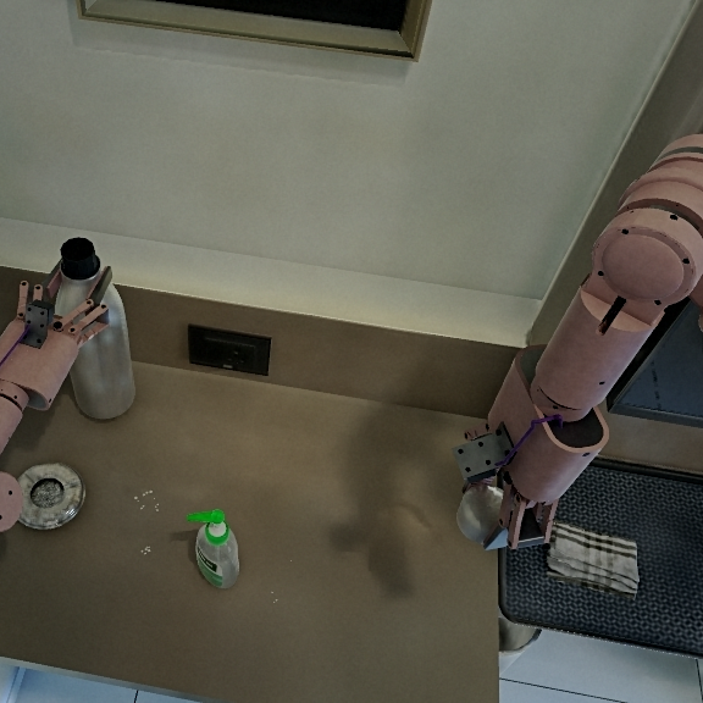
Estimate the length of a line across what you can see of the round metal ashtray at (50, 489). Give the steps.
True size ≈ 9.7 cm
Endpoints: (50, 461), (52, 528)
Size in the image = sqrt((52 - 50)^2 + (528 - 461)^2) = 67 px
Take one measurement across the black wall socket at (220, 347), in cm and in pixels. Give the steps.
True size ≈ 12.3 cm
Endpoints: (187, 342), (269, 356)
Size in the image = sqrt((269 - 187)^2 + (356 - 342)^2) = 83 px
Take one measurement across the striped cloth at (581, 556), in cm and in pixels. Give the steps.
True size ≈ 12.9 cm
Endpoints: (547, 548), (638, 570)
Size in the image = sqrt((638 - 547)^2 + (570 - 548)^2) = 94 px
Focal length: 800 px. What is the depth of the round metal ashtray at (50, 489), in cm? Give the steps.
Distance from the camera = focal length * true size / size in the image = 800 * 9.7 / 67 = 115.8 cm
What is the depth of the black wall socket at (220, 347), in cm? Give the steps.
Distance from the camera = focal length * true size / size in the image = 800 * 12.3 / 83 = 118.6 cm
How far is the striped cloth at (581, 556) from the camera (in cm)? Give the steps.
Distance from the camera = focal length * true size / size in the image = 800 * 12.9 / 94 = 109.8 cm
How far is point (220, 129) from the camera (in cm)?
91.4
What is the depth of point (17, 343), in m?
0.88
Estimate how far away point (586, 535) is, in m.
1.16
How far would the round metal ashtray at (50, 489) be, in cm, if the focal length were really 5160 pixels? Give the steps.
Distance from the camera = focal length * true size / size in the image = 5160 * 9.7 / 67 = 747.0 cm
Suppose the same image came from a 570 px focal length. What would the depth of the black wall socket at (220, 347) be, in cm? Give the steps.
Distance from the camera = focal length * true size / size in the image = 570 * 12.3 / 83 = 84.5 cm
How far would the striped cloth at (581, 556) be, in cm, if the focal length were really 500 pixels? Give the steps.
Distance from the camera = focal length * true size / size in the image = 500 * 12.9 / 94 = 68.6 cm
